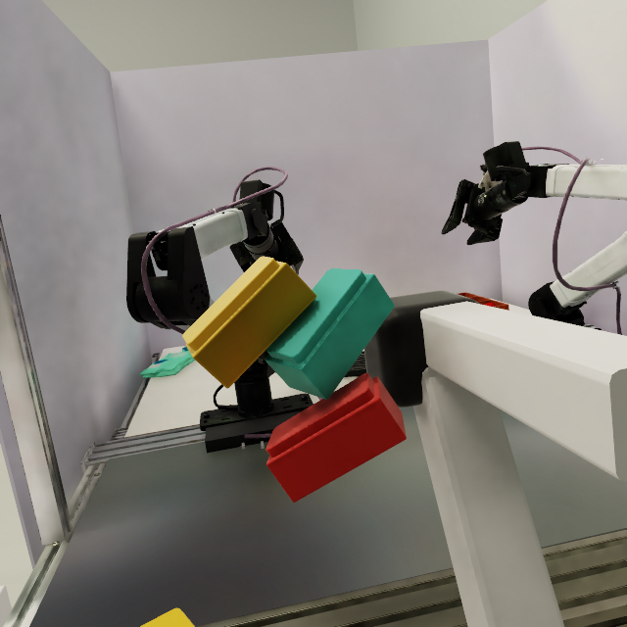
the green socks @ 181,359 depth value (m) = 1.47
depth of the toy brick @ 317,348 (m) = 0.25
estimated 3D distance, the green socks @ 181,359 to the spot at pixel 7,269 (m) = 0.86
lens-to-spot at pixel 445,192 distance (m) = 1.76
